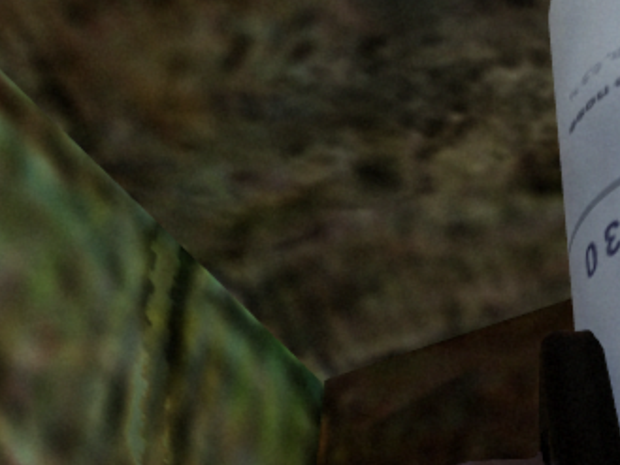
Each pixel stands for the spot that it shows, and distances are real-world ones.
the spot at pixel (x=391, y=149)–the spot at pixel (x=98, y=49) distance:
5.8 centimetres.
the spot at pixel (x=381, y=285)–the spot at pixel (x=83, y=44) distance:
8.5 centimetres.
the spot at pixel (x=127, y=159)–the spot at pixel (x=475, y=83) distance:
7.1 centimetres.
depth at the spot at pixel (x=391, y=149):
28.7 centimetres.
